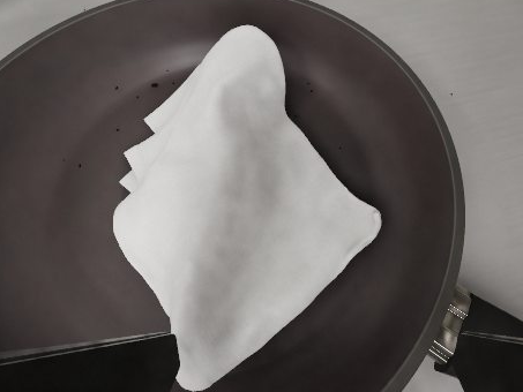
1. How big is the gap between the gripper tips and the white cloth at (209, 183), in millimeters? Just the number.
116
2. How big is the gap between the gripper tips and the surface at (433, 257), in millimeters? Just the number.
122
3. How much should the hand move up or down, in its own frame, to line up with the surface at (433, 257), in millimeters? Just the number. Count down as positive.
37
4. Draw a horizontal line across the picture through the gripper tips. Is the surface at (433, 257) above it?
yes
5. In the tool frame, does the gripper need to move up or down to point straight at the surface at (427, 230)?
down
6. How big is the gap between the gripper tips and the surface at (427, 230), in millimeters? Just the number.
139
